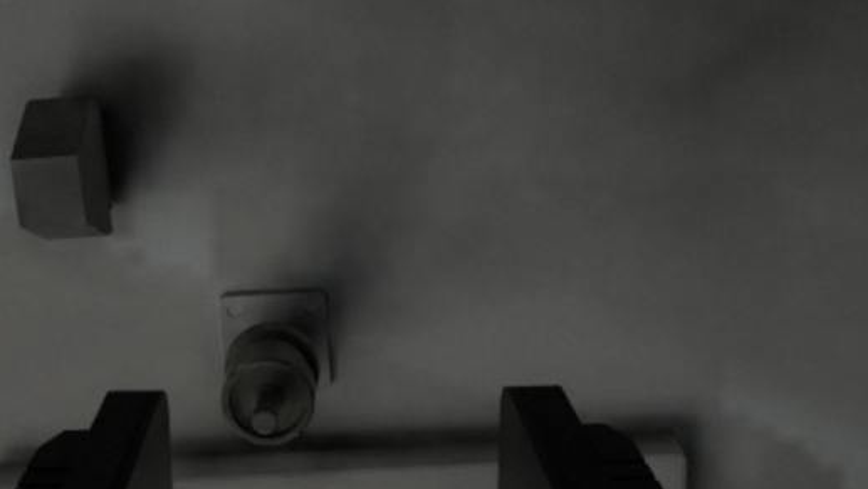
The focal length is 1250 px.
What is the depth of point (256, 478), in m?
0.205
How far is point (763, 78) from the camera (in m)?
0.195
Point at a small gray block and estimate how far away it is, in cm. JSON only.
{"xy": [57, 155], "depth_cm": 17.2}
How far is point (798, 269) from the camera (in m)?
0.203
